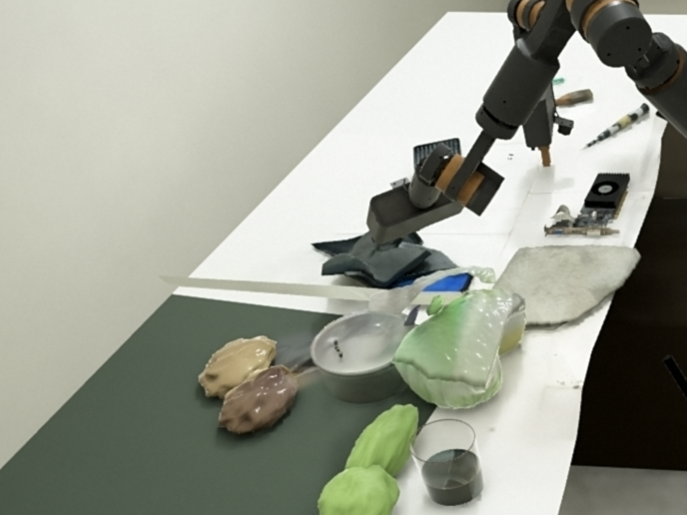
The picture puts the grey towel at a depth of 2.1 metres.
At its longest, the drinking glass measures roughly 0.1 metres.
